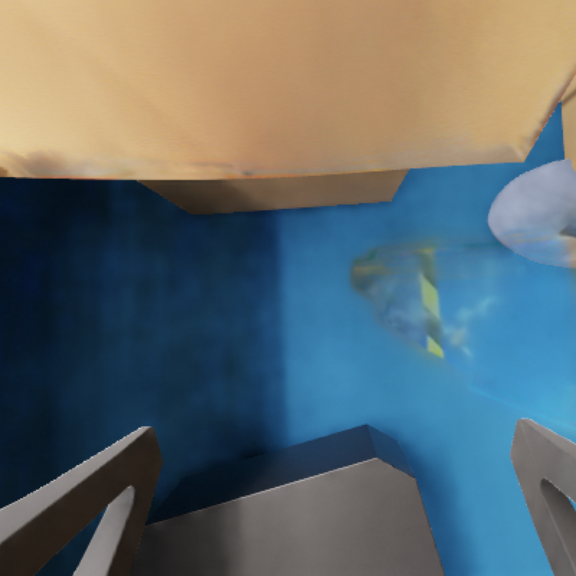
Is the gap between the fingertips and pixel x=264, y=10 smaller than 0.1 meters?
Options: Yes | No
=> No
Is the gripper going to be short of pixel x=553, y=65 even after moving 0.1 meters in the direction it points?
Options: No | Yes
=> Yes
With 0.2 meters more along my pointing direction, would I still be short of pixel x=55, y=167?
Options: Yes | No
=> Yes
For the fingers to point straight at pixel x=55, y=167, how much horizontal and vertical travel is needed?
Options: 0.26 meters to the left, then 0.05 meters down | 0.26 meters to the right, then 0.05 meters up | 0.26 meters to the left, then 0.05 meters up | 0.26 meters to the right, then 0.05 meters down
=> 0.26 meters to the left, then 0.05 meters up
